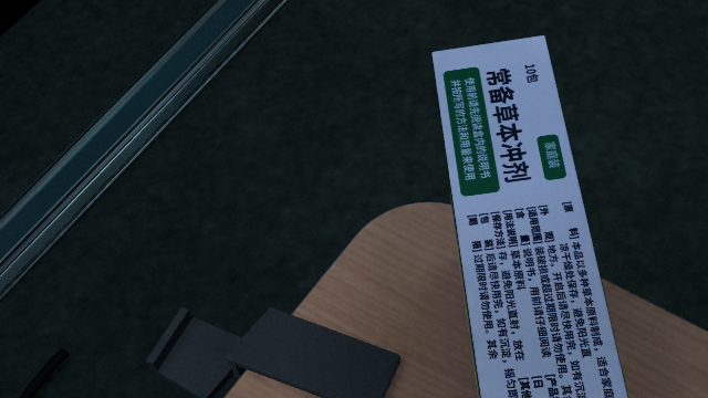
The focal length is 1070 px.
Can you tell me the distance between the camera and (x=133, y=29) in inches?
50.57

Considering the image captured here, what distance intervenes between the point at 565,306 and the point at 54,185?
0.987 metres

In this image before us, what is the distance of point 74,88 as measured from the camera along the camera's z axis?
124.0 cm

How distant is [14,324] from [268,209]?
27.7 cm

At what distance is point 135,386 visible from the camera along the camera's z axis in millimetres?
1003

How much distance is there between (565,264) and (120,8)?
46.21 inches

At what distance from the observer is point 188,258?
1.079 meters

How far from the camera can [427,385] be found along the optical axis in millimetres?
297

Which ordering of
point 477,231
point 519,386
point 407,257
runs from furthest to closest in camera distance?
point 407,257 > point 477,231 > point 519,386

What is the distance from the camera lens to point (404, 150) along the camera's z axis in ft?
3.670

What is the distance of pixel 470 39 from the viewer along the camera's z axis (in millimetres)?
1196

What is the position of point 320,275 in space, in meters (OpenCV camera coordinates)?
(-0.033, 0.075, 1.044)

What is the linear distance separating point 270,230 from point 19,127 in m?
0.344

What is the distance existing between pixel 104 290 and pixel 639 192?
0.540m

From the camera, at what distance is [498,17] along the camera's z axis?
1.210m

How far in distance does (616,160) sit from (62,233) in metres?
0.574

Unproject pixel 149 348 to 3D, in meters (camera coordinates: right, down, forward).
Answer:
(-0.196, 0.144, 1.024)

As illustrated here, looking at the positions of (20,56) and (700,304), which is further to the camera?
(20,56)

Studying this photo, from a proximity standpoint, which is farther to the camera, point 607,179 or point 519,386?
point 607,179

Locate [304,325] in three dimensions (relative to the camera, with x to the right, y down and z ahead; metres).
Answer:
(-0.014, 0.037, 0.311)

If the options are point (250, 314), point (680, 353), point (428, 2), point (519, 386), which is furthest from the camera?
point (428, 2)

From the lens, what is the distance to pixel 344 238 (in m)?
1.066

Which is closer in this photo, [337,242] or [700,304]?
[700,304]
